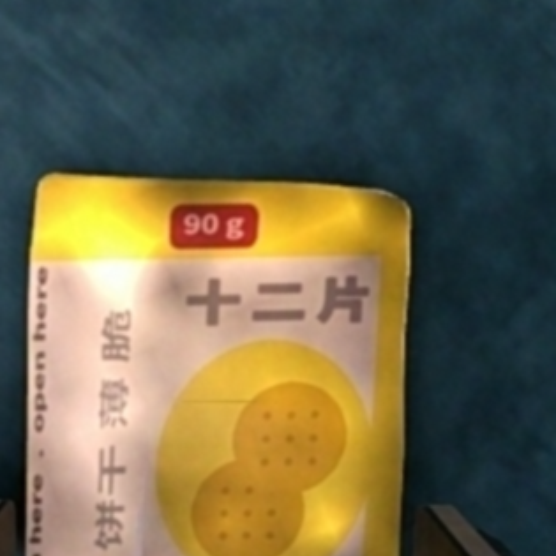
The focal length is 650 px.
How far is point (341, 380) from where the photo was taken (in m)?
0.135

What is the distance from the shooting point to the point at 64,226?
0.128 m

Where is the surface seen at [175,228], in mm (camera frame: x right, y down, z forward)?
(-21, -10, 131)

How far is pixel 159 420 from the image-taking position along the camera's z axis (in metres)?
0.132

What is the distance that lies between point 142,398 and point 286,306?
1.40 inches

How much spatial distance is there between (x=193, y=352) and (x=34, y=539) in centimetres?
5.1

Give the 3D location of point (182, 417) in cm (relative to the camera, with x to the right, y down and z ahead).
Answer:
(-2.0, 2.9, 13.2)

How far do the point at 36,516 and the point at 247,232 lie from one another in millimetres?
74

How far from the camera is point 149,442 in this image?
13.2 cm

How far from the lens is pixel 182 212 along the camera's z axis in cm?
13.0

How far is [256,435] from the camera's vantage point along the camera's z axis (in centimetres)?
13.4

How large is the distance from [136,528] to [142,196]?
0.226 feet

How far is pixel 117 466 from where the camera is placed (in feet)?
0.429

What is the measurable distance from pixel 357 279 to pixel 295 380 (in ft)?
0.081

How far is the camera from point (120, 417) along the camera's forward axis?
13.1 cm

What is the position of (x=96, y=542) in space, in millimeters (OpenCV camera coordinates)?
(-38, 56, 130)

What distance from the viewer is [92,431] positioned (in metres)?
0.130

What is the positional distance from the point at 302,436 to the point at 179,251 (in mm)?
46
